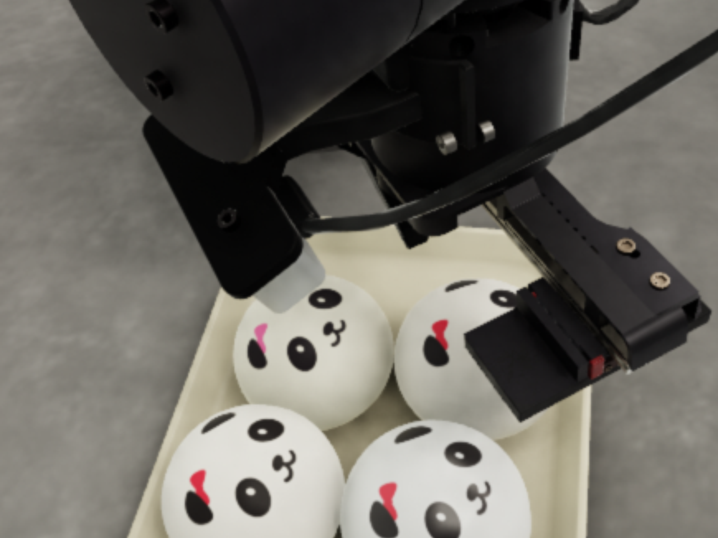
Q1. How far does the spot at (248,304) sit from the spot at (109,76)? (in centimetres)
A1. Around 22.2 cm

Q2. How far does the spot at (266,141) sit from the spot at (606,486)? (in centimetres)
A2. Around 24.1 cm

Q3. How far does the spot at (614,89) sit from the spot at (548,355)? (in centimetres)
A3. Around 29.7 cm

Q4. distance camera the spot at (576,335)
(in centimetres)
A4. Around 21.9 cm

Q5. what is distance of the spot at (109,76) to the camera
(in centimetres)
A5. Around 53.9 cm

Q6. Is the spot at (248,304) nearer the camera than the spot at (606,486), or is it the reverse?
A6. The spot at (606,486)

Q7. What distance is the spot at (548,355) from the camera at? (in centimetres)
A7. Around 22.6 cm

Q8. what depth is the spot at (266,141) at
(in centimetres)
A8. Around 15.1 cm

